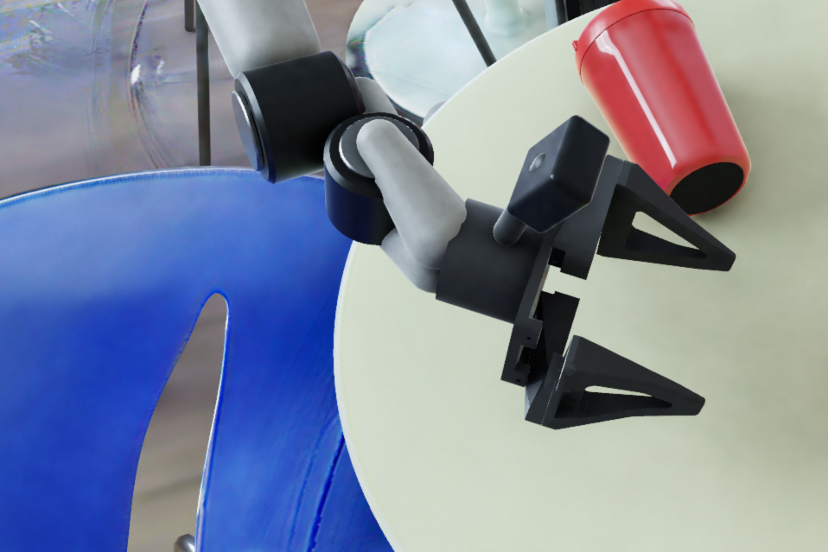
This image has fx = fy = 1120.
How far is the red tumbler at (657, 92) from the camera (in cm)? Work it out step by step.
Actual size ≈ 13.9 cm
Edge pixels: (621, 20), (715, 208)
Size in pixels = √((715 − 621)² + (208 − 20)²) = 210 px
Distance from the camera = focal length × actual size ÷ size in pixels = 1120 × 13.9 ÷ 210 = 74.1 cm
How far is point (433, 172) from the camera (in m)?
0.579
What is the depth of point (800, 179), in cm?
75.7
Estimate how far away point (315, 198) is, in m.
0.919
